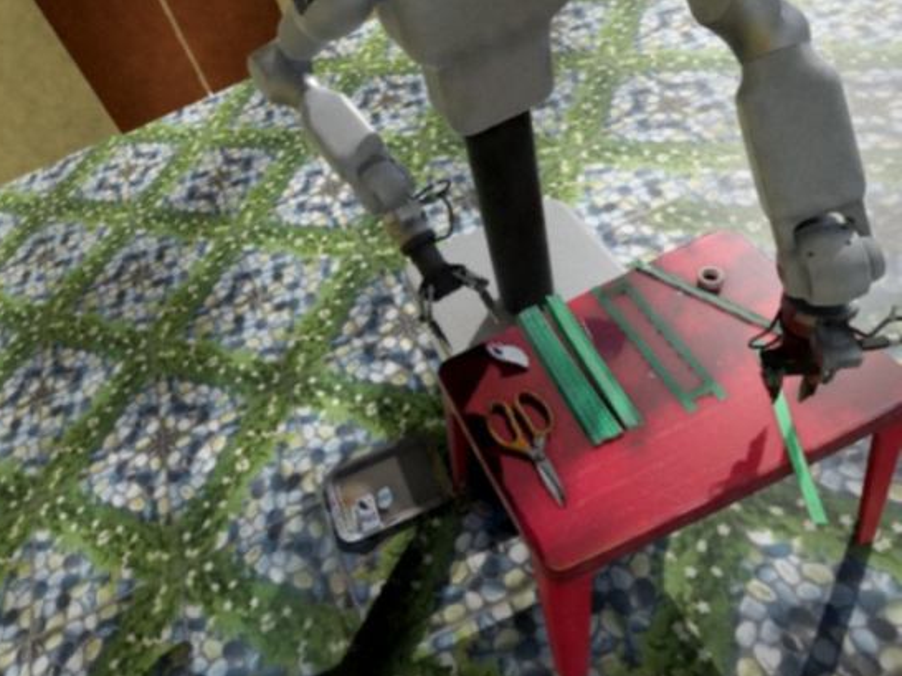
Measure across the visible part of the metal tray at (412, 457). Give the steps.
Real span ≈ 29.6 cm
Edge pixels: (332, 509), (442, 462)
Span in pixels = √((442 - 332)² + (509 - 462)²) = 120 px
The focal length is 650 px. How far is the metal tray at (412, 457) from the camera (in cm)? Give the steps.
Distance = focal length × real span / span in pixels = 650 × 29.6 / 120 = 160.3 cm
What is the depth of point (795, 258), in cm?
74.4
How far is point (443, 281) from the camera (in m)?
1.094
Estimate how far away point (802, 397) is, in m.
0.948
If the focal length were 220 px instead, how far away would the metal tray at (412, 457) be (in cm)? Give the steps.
Distance = focal length × real span / span in pixels = 220 × 29.6 / 120 = 54.3 cm
